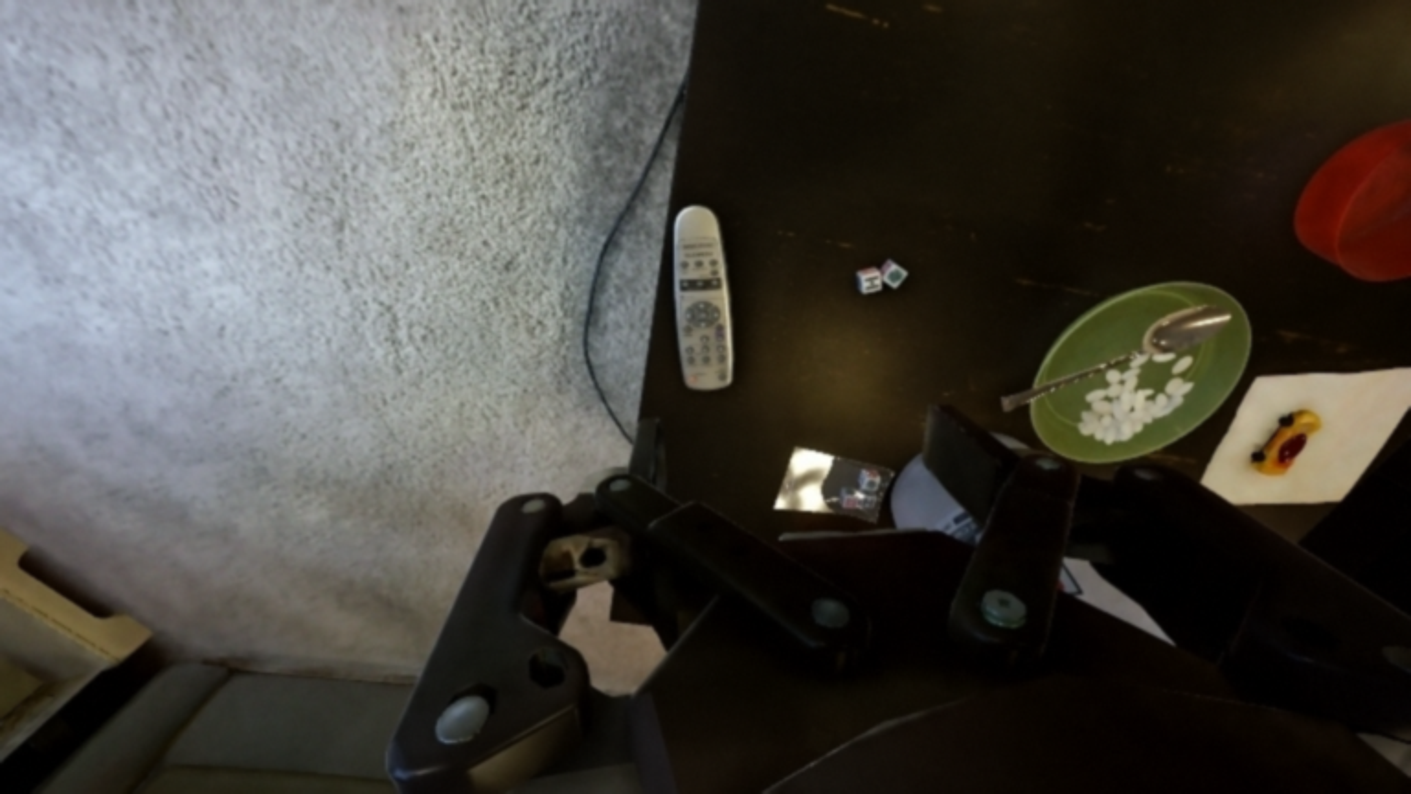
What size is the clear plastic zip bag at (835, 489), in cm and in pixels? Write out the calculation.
Real span ≈ 10.8 cm
Opposite edges: (784, 477), (881, 500)
Span in pixels = √((881 - 784)² + (500 - 477)²) = 100 px
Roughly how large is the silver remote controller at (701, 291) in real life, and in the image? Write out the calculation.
Real span ≈ 16.5 cm
Opposite edges: (696, 204), (708, 389)
Span in pixels = √((708 - 696)² + (389 - 204)²) = 185 px
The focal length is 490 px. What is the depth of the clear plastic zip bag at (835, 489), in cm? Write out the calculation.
Depth = focal length × real span / span in pixels = 490 × 10.8 / 100 = 52.9 cm
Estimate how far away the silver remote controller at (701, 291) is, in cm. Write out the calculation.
Depth = focal length × real span / span in pixels = 490 × 16.5 / 185 = 43.7 cm
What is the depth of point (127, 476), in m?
1.032
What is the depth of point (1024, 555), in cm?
8.0
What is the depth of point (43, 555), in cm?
114.3
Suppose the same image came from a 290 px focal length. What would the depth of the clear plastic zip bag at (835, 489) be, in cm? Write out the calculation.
Depth = focal length × real span / span in pixels = 290 × 10.8 / 100 = 31.3 cm
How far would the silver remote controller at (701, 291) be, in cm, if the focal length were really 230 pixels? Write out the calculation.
Depth = focal length × real span / span in pixels = 230 × 16.5 / 185 = 20.5 cm
